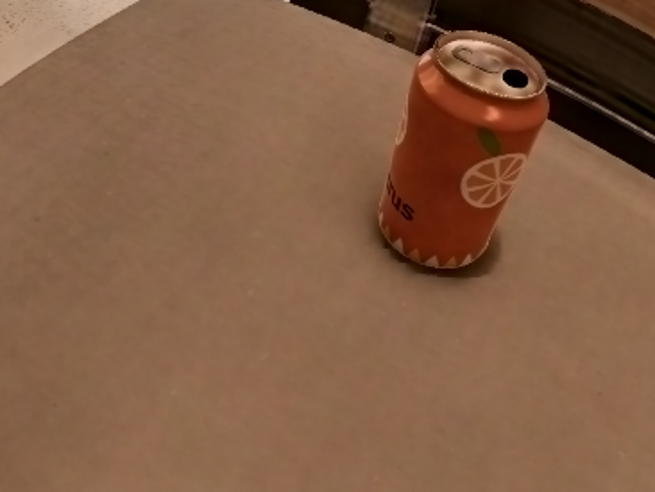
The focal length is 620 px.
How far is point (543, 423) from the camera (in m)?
0.303
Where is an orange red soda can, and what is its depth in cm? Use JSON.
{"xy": [460, 140], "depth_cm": 26.4}
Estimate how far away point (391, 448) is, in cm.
28.2
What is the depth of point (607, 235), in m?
0.389
